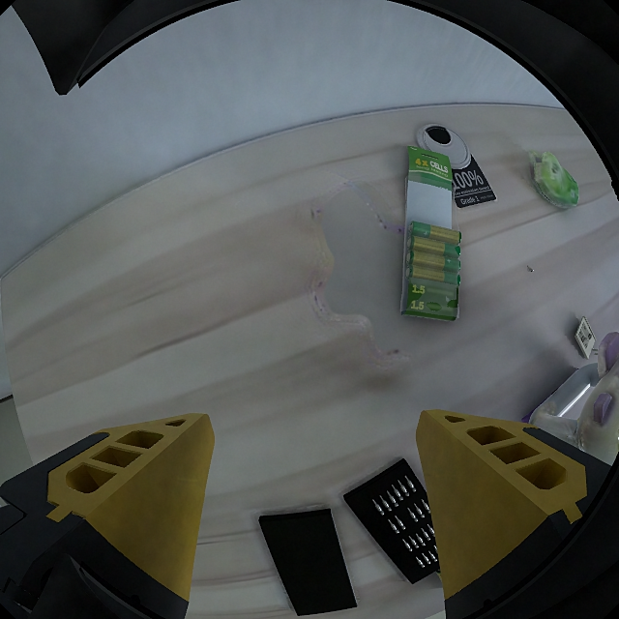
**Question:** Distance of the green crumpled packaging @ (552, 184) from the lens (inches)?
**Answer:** 9.8 inches

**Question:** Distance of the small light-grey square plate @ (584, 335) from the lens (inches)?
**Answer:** 9.2 inches

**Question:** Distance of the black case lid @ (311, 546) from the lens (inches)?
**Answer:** 8.0 inches

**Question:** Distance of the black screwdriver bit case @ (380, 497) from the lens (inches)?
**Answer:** 8.3 inches

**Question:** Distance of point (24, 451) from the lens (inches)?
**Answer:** 34.0 inches

